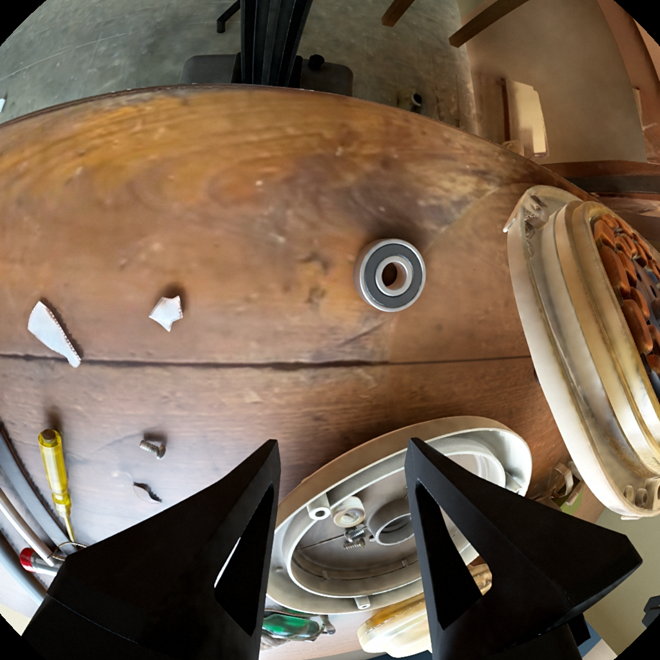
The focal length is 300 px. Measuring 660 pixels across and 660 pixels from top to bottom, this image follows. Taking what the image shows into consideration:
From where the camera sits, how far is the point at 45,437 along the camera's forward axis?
101 millimetres

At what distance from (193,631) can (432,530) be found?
0.070 metres

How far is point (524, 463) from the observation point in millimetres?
162

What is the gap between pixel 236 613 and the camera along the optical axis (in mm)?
52

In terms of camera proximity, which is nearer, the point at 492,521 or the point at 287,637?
the point at 492,521

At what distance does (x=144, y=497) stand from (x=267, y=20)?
58.4 cm

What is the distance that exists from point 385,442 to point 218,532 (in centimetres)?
9.6

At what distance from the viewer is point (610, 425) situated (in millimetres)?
71

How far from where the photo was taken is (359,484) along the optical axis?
0.427ft

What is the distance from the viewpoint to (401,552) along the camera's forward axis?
0.653 feet

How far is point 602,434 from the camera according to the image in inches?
2.94

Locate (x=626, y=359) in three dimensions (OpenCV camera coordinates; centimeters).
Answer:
(10.2, 1.0, 6.7)

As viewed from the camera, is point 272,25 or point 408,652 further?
point 272,25

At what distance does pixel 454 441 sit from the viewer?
14.7 centimetres

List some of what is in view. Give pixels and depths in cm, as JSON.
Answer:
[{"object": "yellow tester screwdriver", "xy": [57, 468], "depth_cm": 10.7}, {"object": "silver ball bearing", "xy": [403, 260], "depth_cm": 12.4}, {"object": "white scrap", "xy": [42, 329], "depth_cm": 9.7}]

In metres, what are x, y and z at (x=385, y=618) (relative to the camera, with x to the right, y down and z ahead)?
(0.053, 0.276, 0.189)

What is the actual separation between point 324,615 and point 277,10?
2.332 feet
